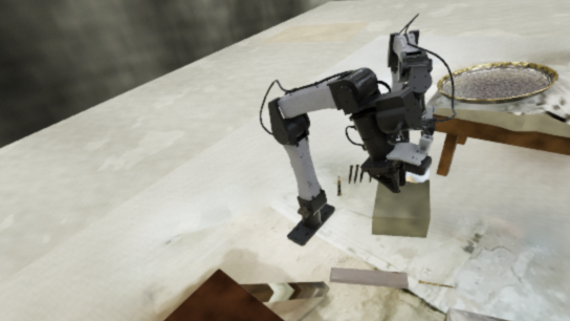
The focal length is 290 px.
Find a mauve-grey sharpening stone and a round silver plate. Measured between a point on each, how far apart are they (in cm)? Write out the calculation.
Mauve-grey sharpening stone: pixel (353, 279), depth ≈ 81.2 cm
Round silver plate: pixel (487, 85), depth ≈ 95.6 cm
Difference across the image ≈ 75.9 cm
Depth difference = 95.6 − 81.2 = 14.4 cm
Straight-line distance = √(difference across the image² + depth difference²) = √(75.9² + 14.4²) = 77.3 cm
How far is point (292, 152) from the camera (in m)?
0.81
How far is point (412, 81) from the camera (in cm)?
75.1
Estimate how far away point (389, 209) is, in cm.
90.0
